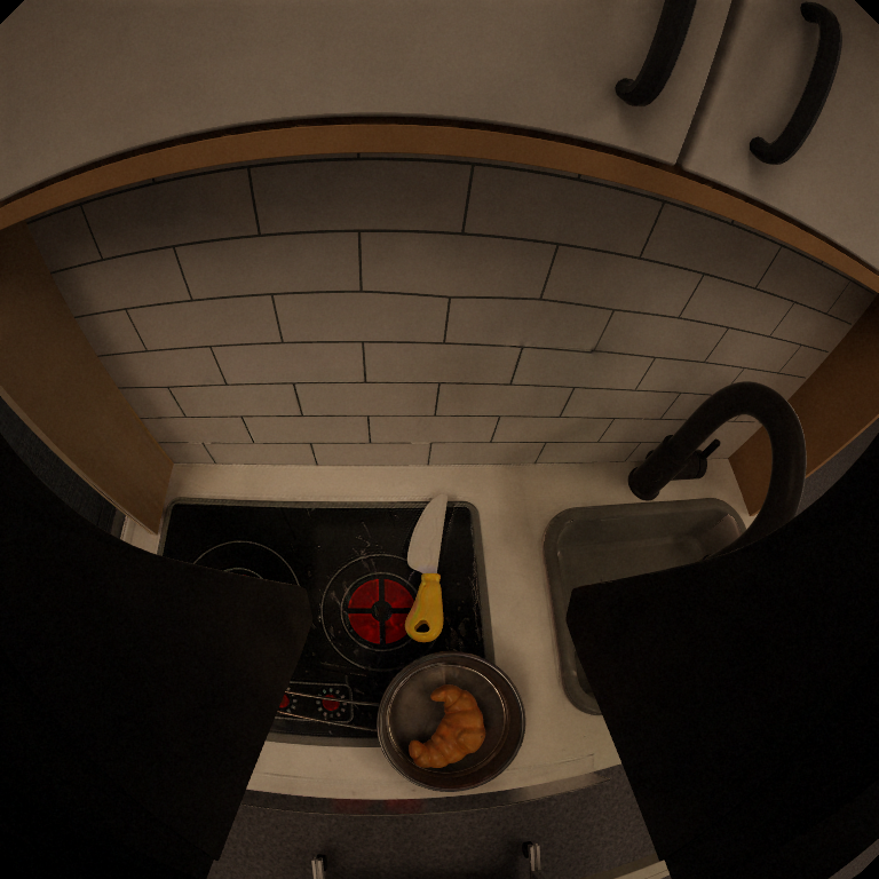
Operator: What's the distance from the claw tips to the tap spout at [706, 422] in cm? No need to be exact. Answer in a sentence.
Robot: Measured at the fingertips, my distance to the tap spout at [706, 422] is 28 cm.
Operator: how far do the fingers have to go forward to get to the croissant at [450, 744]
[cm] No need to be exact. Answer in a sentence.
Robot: The forward offset of the croissant at [450, 744] from the gripper's fingertips along the gripper's axis is 6 cm.
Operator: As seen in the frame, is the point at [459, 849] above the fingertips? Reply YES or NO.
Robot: NO.
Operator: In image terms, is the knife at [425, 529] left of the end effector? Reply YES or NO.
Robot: YES.
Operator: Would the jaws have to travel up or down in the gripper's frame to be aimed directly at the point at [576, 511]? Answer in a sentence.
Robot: In the gripper frame, pointing straight at the point at [576, 511] requires the gripper to move down.
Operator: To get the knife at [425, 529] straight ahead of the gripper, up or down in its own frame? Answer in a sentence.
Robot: To aim directly at the knife at [425, 529], the end effector must shift, in its own frame, down.
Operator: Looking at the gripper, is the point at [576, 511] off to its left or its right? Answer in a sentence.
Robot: To bring the tool in line with the point at [576, 511], nudge it right.
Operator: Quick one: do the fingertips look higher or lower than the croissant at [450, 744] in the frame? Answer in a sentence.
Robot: In the frame, the fingertips appear higher than the croissant at [450, 744].
